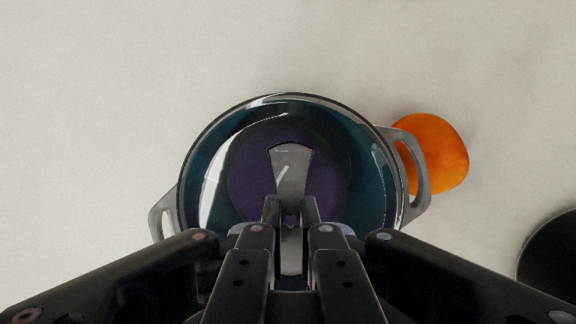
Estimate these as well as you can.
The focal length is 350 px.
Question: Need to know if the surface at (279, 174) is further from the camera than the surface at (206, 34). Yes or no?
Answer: no

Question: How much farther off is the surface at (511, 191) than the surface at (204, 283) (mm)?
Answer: The surface at (511, 191) sits 154 millimeters further back.

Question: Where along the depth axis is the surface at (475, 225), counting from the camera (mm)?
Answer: 269 millimeters or so.

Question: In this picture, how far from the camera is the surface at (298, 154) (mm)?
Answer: I'd say 156 millimeters.

